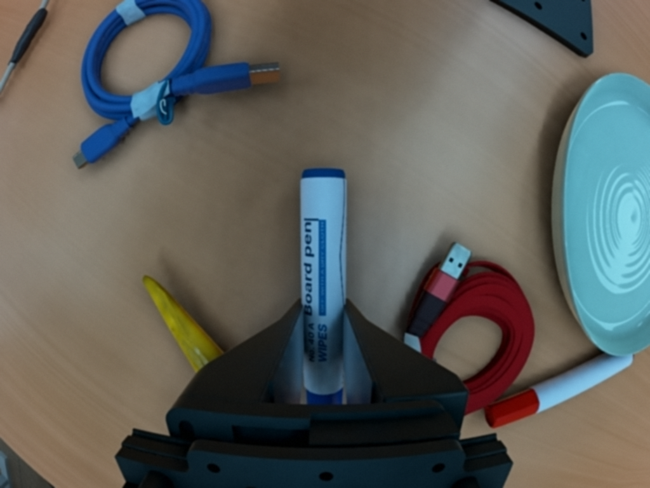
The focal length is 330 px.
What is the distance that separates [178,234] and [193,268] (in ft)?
0.062

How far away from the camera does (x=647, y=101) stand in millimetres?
133

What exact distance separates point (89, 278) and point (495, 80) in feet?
0.850

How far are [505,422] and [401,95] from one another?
19.3 cm

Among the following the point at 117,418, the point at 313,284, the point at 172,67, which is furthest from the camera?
the point at 117,418

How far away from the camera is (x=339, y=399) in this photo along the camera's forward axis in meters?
0.137

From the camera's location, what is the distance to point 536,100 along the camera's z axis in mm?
149

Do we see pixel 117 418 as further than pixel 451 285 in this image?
Yes

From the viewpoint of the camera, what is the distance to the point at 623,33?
141mm

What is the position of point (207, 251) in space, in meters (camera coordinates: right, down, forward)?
(-0.059, 0.004, 0.156)

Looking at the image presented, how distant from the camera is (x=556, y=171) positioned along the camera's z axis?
5.55 inches

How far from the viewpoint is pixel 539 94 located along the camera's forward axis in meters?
0.149

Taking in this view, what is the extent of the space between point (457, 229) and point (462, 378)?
3.39 inches

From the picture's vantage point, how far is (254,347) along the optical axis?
0.089 meters

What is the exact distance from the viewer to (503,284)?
14.9cm

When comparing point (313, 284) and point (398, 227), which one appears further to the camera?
point (398, 227)

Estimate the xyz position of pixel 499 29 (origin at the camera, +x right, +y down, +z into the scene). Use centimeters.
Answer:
(10.4, -12.7, 14.4)

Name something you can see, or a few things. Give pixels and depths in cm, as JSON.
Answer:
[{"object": "white marker", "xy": [581, 380], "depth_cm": 15.0}, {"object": "coiled red usb cable", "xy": [470, 296], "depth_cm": 14.8}, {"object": "board pen", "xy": [327, 269], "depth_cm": 12.4}, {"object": "coiled blue usb cable", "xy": [200, 84], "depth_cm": 12.6}]
